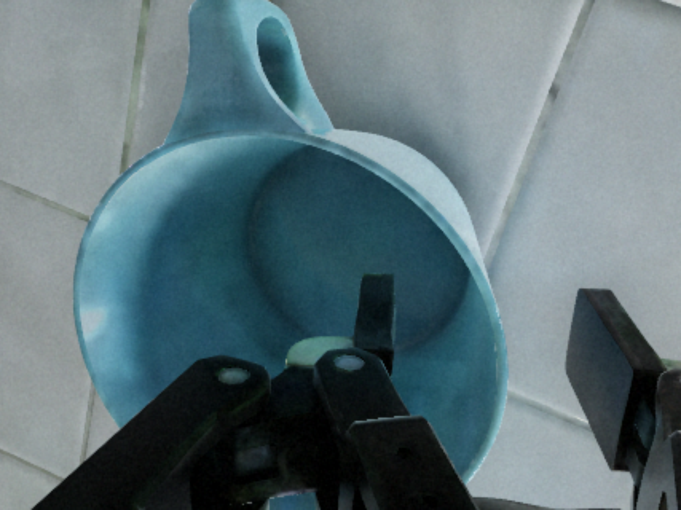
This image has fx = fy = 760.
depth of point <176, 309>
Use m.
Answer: 0.199 metres
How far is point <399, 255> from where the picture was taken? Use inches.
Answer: 8.2 inches
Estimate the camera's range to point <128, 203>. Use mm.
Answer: 166 millimetres
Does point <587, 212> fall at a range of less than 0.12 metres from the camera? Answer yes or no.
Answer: no
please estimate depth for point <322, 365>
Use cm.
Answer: 12.2 centimetres
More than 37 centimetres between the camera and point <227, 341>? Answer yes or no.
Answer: no
